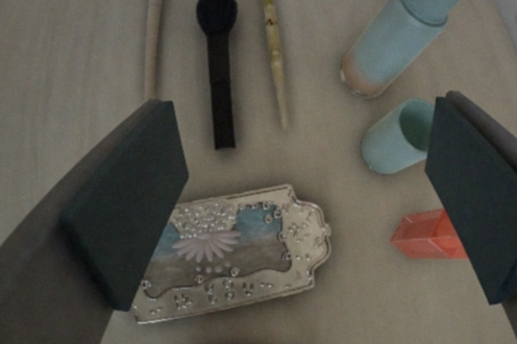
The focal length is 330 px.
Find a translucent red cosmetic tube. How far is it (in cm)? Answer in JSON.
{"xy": [417, 236], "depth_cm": 17.0}
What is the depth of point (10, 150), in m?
0.15
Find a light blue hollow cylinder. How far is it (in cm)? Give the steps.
Position in the image: (396, 147)
Edge pixels: (385, 116), (420, 160)
Span in the image = sqrt((420 - 385)^2 + (160 - 116)^2) = 56 px
True span: about 3.1 cm
Depth = focal length * true span / span in the image = 330 * 3.1 / 56 = 18.3 cm
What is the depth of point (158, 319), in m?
0.14
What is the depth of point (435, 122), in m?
0.07
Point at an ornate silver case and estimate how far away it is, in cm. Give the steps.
Position in the image: (229, 247)
Edge pixels: (216, 197), (238, 306)
Span in the image = sqrt((238 - 216)^2 + (306 - 197)^2) = 111 px
True span: about 5.7 cm
Depth = focal length * true span / span in the image = 330 * 5.7 / 111 = 16.9 cm
